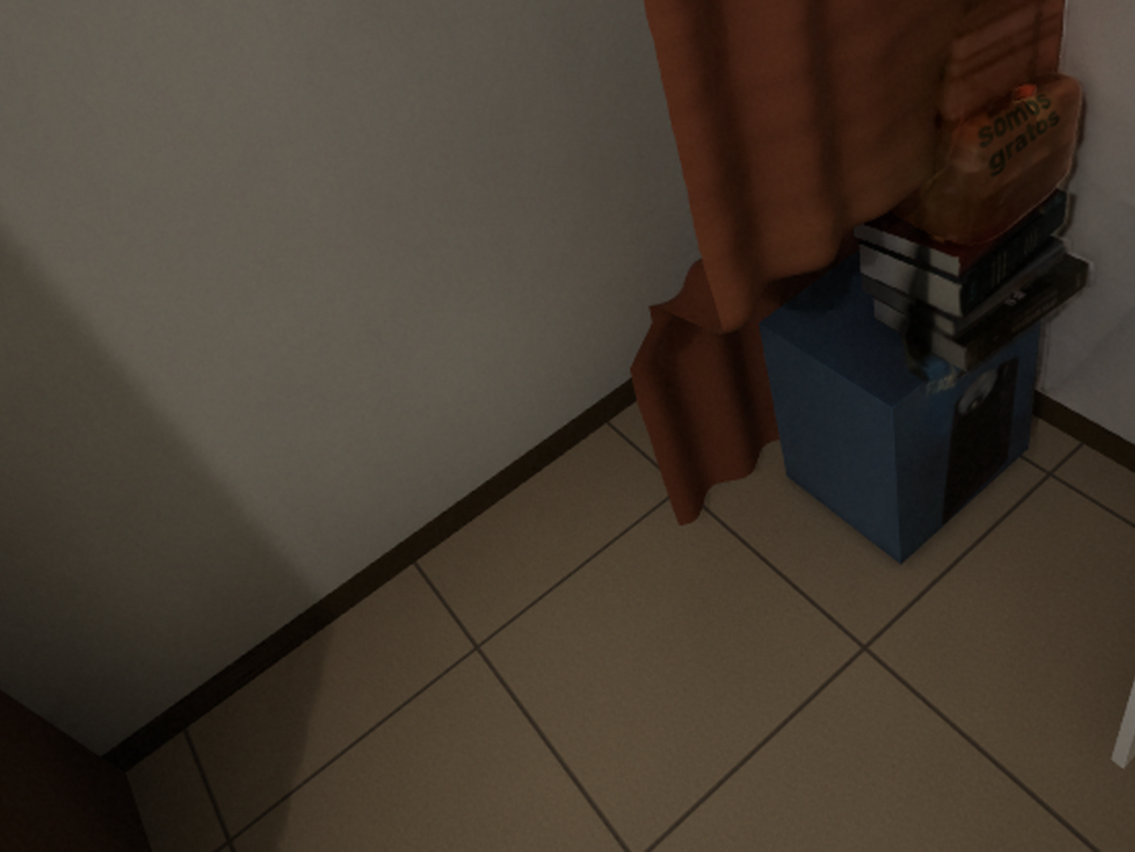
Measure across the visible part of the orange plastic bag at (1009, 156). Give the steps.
Real span: about 25.5 cm
Endpoints: (940, 238), (1076, 80)
Span in the image = sqrt((1076 - 940)^2 + (238 - 80)^2) = 208 px
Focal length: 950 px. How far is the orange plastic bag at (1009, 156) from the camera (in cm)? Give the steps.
Distance from the camera = focal length * real span / span in the image = 950 * 25.5 / 208 = 116.5 cm
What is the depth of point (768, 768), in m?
1.346
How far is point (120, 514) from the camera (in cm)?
134.5
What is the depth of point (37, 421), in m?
1.216
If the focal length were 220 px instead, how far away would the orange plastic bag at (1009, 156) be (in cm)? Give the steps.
Distance from the camera = focal length * real span / span in the image = 220 * 25.5 / 208 = 27.0 cm
